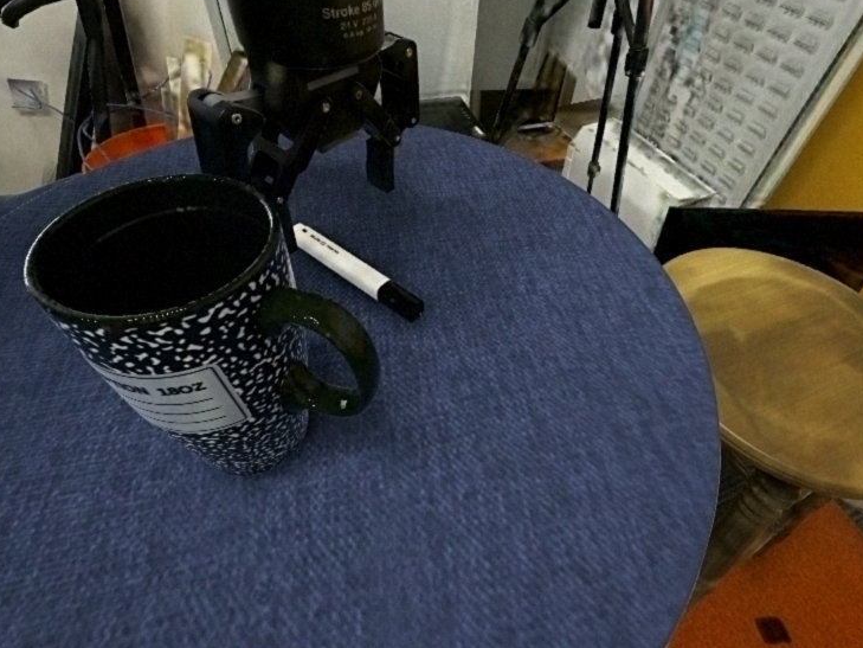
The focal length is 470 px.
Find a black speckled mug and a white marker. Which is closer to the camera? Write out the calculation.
Black speckled mug: at (121, 256), depth ≈ 21.3 cm
White marker: at (356, 277), depth ≈ 37.2 cm
Comparison: 21.3 < 37.2
Closer to the camera: black speckled mug
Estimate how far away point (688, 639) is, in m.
0.852
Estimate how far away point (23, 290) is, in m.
0.356
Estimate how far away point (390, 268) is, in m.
0.403
